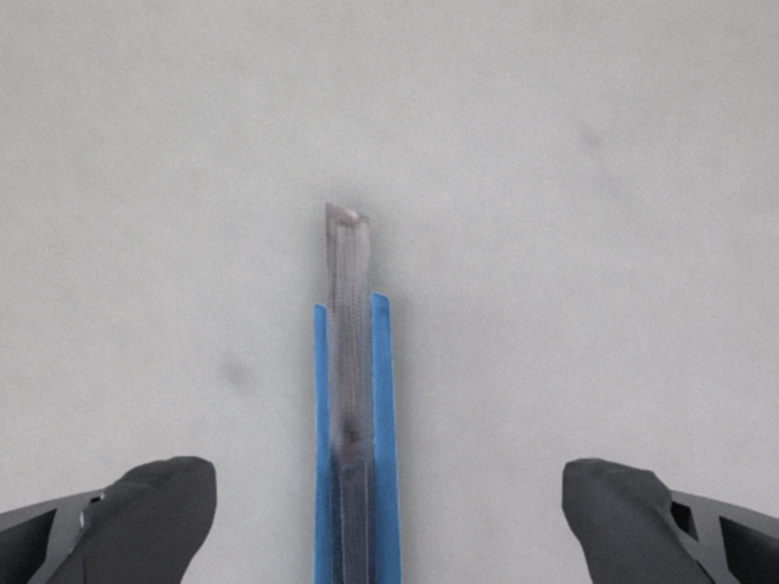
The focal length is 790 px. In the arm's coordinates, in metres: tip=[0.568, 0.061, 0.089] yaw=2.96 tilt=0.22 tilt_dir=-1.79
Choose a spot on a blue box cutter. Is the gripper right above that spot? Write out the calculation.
Blue box cutter: pixel (365, 415)
Spot straight below the gripper: (376, 438)
Gap right in the image ~ -0.003 m
Gap up in the image ~ 0.005 m
Image right, in the arm's axes = (cos(yaw), sin(yaw)) = (cos(2.96), sin(2.96)) = (-0.984, 0.181)
Image up, in the arm's axes = (-sin(yaw), cos(yaw)) = (-0.181, -0.984)
Move = gap right * image right + gap up * image up = -0.003 * (-0.984, 0.181) + 0.005 * (-0.181, -0.984) = (0.002, -0.005) m
Goal = tip + move = (0.568, 0.061) + (0.002, -0.005) = (0.570, 0.056) m
Distance to move = sqrt(0.002**2 + (-0.005)**2) = 0.005 m
Lined up (within 0.02 m)? 0.005 < 0.02, so yes
